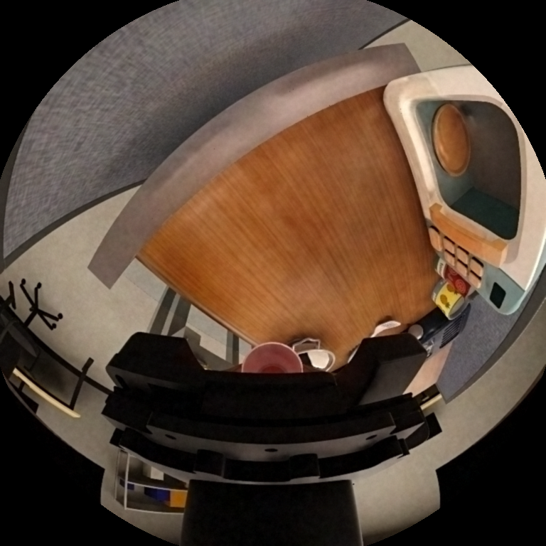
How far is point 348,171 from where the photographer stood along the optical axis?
0.157m

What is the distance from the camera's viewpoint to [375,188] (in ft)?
0.550

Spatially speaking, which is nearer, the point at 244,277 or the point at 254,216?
the point at 254,216

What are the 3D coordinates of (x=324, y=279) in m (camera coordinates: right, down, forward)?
(0.059, 0.007, 0.223)

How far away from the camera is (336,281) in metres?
0.227

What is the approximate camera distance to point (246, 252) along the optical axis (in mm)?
194

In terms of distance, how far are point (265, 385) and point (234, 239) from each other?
0.529ft

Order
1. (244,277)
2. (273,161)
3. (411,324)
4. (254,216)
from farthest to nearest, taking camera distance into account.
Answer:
(411,324) > (244,277) > (254,216) > (273,161)

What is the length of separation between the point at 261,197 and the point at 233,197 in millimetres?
24

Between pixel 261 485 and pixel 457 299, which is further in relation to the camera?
pixel 457 299

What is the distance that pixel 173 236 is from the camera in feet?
0.571

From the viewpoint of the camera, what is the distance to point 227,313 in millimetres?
237

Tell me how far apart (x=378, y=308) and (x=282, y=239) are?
0.623 feet

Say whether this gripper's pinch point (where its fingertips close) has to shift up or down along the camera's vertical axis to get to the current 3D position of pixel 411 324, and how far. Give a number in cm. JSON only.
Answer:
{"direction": "down", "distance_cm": 2.3}

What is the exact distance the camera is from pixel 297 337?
27.9 centimetres

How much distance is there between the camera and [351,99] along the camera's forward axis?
118 mm

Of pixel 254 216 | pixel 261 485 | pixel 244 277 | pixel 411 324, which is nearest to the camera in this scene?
pixel 261 485

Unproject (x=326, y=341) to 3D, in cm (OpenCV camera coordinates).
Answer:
(8.5, 10.9, 29.5)

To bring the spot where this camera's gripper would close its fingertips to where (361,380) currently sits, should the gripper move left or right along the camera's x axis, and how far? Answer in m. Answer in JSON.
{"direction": "right", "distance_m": 0.028}

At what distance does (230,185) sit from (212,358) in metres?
0.303

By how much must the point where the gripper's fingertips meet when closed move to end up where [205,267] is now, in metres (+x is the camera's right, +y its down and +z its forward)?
(-0.067, -0.083, 0.047)

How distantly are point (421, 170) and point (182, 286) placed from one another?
0.921 feet

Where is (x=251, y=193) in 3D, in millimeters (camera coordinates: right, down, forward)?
(-19, -68, 162)

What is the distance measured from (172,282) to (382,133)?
10.55 inches

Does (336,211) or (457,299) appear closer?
(336,211)

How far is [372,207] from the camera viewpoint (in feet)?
0.588

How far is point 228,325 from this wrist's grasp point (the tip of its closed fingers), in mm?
114
